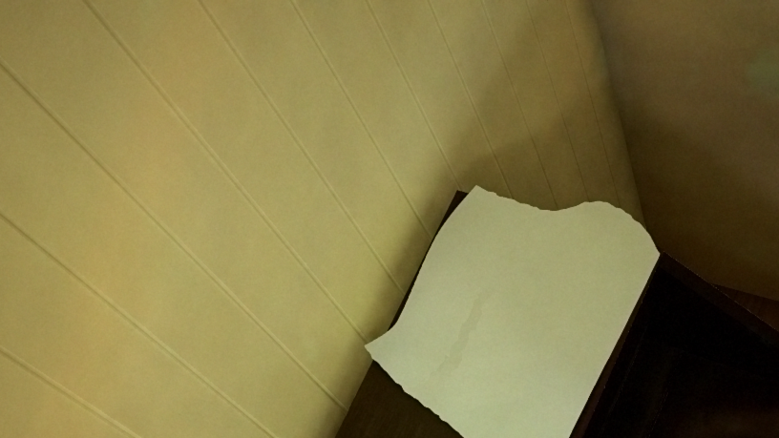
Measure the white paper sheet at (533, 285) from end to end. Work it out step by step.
Actual size ≈ 31.4 cm
Edge pixels: (449, 424), (585, 202)
Size in pixels = √((585 − 449)² + (424 − 202)²) = 260 px
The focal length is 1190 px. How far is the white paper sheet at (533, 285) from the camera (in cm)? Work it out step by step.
Distance from the camera = focal length × actual size / size in pixels = 1190 × 31.4 / 260 = 143.7 cm
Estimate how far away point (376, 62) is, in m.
1.27
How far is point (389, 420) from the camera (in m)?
1.39
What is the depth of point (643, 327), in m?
1.47
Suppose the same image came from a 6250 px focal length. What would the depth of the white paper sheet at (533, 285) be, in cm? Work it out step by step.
Distance from the camera = focal length × actual size / size in pixels = 6250 × 31.4 / 260 = 754.8 cm
